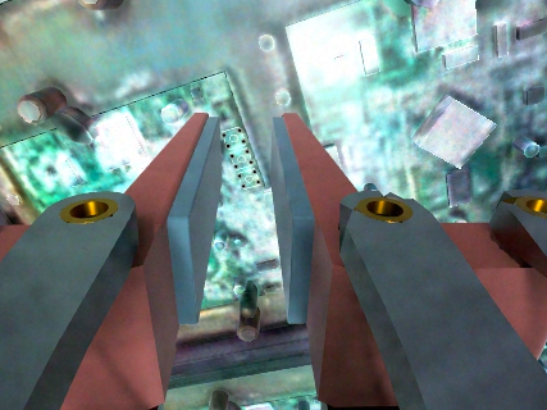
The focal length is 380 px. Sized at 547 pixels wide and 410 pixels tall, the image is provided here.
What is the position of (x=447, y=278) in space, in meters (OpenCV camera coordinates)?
(0.014, 0.006, 0.032)

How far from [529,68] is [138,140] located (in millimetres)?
137

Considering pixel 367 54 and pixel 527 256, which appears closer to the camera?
pixel 527 256

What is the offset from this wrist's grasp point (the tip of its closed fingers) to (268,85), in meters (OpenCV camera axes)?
(0.006, -0.027, 0.026)

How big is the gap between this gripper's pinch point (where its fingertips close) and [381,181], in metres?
0.065

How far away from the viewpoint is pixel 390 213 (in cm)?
4.5

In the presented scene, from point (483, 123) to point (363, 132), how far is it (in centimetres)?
3.9

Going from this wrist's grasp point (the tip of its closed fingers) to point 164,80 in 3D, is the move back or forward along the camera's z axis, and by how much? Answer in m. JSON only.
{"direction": "forward", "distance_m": 0.026}

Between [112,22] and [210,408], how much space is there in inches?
7.38

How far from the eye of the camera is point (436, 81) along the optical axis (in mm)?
132

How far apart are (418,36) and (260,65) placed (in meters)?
0.051

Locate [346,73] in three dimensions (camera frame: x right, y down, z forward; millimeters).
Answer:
(25, -45, 131)

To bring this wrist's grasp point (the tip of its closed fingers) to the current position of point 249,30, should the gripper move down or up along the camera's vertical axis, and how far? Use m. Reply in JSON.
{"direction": "up", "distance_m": 0.043}

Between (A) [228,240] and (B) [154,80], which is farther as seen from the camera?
(A) [228,240]

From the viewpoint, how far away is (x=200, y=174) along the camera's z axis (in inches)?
2.61

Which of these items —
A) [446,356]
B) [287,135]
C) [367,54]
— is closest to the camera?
[446,356]

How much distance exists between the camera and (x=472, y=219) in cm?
15.7

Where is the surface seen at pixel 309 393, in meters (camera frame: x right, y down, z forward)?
(0.020, 0.104, 0.212)

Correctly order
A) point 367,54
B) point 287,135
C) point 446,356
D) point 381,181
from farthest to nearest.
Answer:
point 381,181 > point 367,54 > point 287,135 > point 446,356

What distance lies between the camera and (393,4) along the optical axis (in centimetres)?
12.1

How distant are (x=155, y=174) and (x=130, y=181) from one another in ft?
0.314

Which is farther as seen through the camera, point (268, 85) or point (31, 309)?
point (268, 85)

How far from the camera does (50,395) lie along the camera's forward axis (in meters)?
0.023

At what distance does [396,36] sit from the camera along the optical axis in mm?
125

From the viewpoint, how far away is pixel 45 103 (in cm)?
12.5

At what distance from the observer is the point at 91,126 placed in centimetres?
13.7

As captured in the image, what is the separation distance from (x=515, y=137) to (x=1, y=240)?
0.156m
